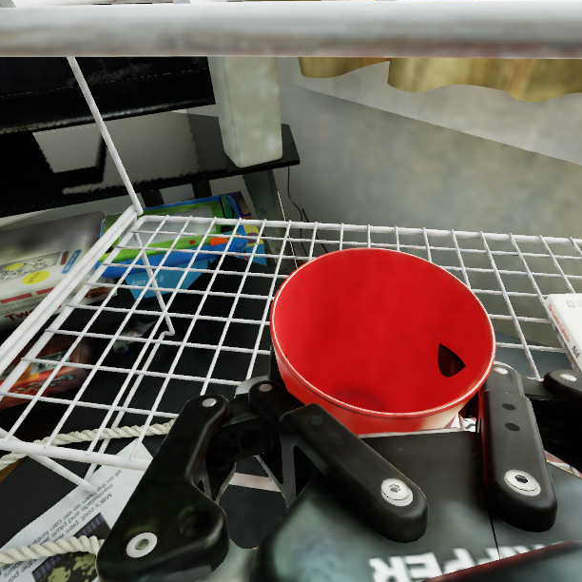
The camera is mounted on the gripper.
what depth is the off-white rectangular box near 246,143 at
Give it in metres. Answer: 0.654 m
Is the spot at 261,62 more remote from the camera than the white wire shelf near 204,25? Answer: yes
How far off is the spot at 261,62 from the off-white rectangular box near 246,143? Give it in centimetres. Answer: 13.1 cm
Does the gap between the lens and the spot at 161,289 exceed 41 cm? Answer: no
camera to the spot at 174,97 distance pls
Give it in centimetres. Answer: 71.5 cm
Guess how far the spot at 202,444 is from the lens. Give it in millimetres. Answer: 93 mm
